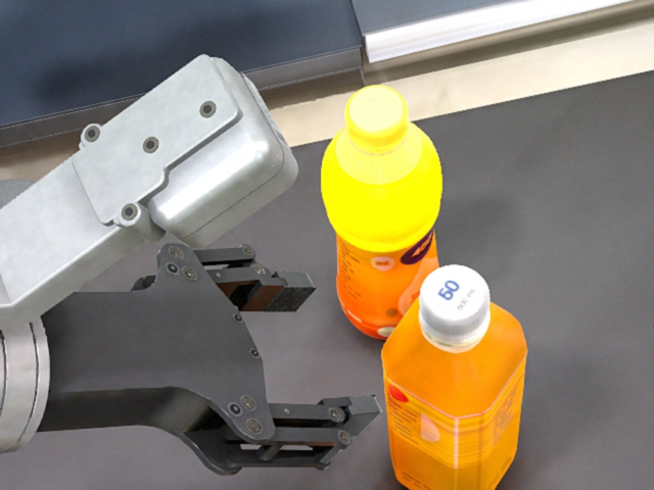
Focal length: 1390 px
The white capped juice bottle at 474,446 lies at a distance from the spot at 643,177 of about 28.1 cm.
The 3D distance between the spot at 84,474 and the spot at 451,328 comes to 29.8 cm.
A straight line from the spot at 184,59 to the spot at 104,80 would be 10.6 cm long.
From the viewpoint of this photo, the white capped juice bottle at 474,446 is 70.2 cm away.
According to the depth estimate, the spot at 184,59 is 179.1 cm from the camera.
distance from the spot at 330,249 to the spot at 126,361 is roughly 41.8 cm
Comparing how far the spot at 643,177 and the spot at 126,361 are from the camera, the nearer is the spot at 126,361.
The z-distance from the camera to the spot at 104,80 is 178.7 cm.
